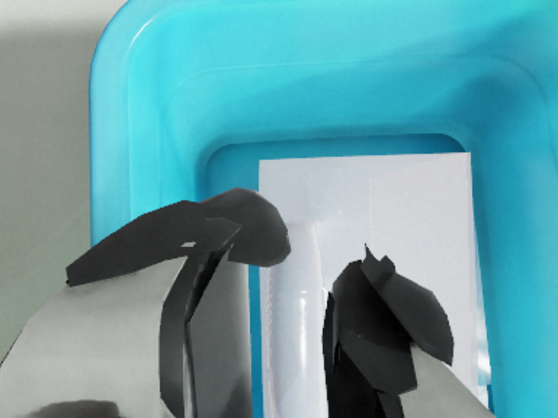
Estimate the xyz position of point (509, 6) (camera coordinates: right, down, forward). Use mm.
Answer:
(63, -56, 177)

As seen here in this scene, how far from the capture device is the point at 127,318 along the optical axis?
2.65 inches

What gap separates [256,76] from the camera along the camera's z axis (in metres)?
0.210

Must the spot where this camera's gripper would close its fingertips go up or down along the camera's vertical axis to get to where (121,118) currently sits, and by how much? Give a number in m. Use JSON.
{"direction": "up", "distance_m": 0.038}

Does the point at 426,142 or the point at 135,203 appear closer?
the point at 135,203

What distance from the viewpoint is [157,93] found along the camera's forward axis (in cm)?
19.2

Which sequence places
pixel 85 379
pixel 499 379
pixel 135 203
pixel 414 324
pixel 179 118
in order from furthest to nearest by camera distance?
pixel 499 379
pixel 179 118
pixel 135 203
pixel 414 324
pixel 85 379

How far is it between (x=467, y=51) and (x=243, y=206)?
142 millimetres

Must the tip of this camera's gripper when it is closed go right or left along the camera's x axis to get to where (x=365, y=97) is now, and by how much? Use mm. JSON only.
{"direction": "right", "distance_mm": 29}

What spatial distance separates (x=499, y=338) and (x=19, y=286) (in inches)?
7.41

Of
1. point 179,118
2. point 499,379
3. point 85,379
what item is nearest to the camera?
point 85,379

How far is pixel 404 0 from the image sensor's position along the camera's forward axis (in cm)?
17.1

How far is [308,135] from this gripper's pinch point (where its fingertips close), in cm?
15.4

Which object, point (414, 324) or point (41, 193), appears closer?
point (414, 324)

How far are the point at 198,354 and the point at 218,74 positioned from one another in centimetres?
14.7

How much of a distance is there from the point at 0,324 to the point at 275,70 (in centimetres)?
14.8

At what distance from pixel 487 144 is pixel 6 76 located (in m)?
0.199

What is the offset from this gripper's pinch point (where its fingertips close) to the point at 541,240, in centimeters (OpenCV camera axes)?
(8.2, -0.5, 9.3)

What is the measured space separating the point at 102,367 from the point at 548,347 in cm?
17.7

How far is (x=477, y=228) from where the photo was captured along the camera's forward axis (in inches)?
10.05

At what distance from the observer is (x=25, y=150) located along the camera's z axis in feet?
0.868

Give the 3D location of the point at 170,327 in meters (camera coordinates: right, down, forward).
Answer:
(-0.011, 0.012, 0.067)

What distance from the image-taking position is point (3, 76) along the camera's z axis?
0.270m

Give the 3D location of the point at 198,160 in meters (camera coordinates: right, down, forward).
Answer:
(-0.032, -0.020, 0.258)

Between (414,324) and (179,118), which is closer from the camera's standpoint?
(414,324)

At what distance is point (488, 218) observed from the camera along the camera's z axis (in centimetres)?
25.1

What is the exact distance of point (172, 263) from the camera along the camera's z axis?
73mm
